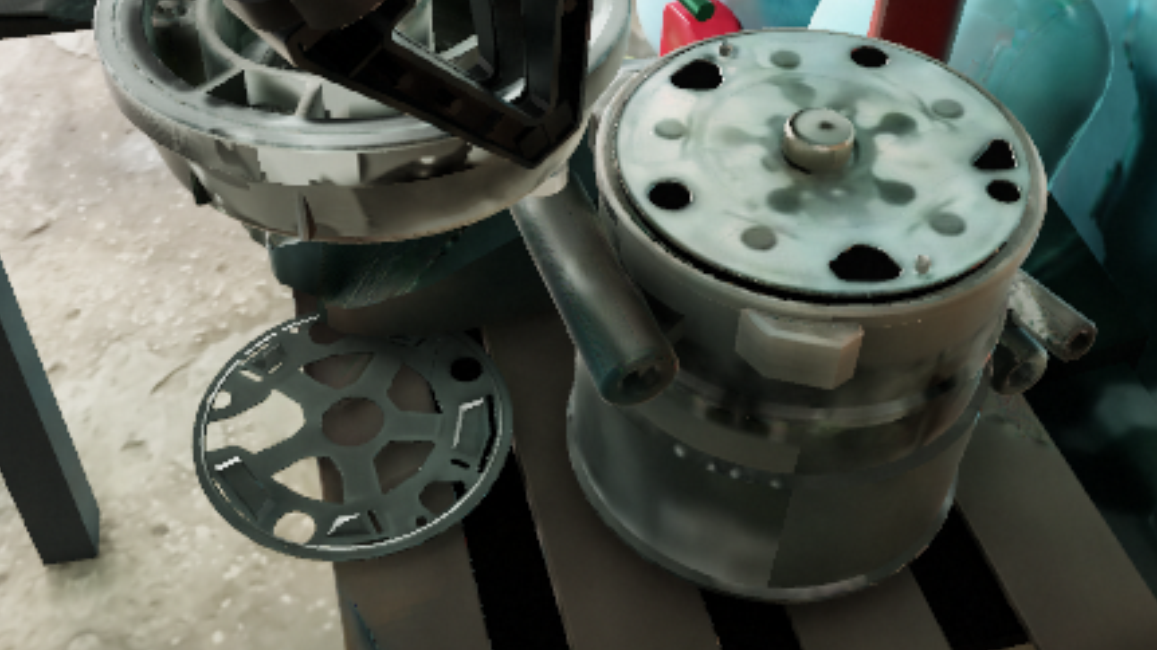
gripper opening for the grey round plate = 97mm.
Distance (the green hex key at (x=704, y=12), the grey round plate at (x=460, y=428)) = 171mm.
